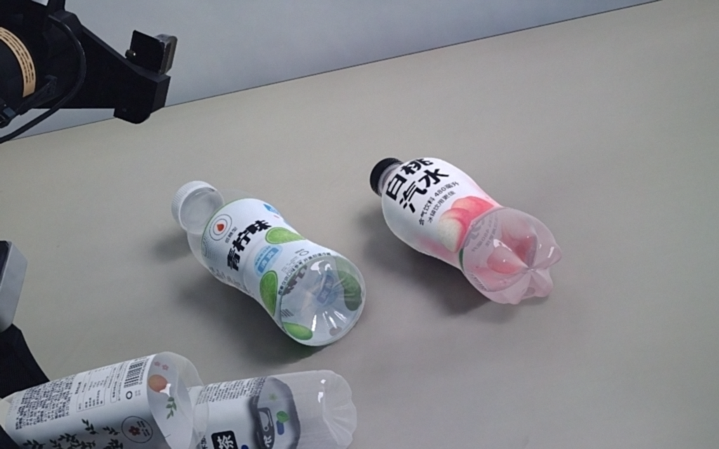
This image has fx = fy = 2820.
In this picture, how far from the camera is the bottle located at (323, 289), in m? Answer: ~2.04 meters.
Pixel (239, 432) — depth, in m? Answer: ~1.94 meters.
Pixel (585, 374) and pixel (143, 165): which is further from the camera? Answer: Pixel (143, 165).
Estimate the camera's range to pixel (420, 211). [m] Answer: ~2.04 meters.
